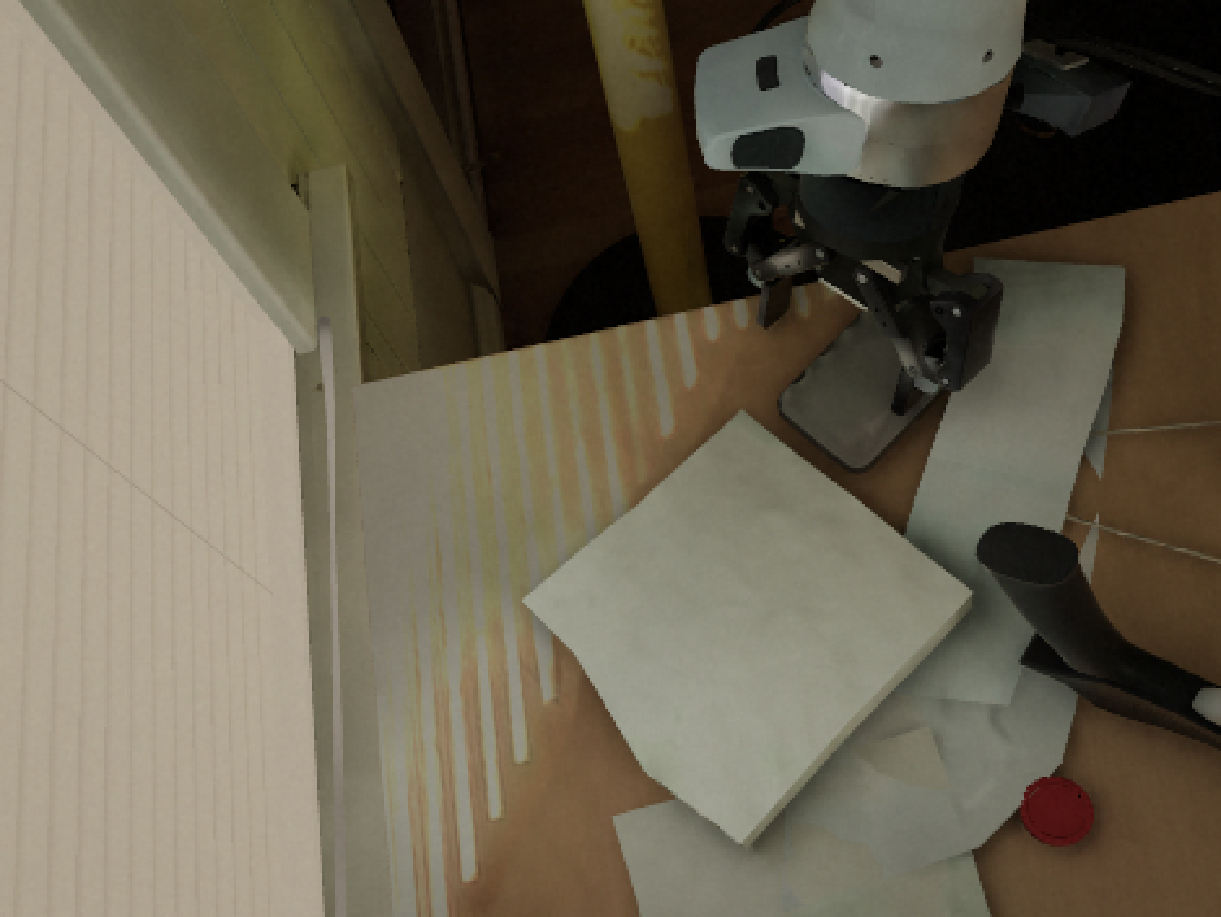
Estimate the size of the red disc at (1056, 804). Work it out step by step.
Actual span ≈ 3.2 cm
Edge pixels: (1056, 776), (1056, 846)
Span in the image = 846 - 776 = 70 px
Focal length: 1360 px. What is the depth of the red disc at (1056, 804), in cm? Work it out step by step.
Distance from the camera = focal length · actual span / span in the image = 1360 · 3.2 / 70 = 62.2 cm
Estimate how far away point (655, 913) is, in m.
0.671
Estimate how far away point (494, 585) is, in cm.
76.5
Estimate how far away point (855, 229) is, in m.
0.623
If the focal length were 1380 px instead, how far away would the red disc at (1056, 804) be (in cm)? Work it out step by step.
Distance from the camera = focal length · actual span / span in the image = 1380 · 3.2 / 70 = 63.1 cm
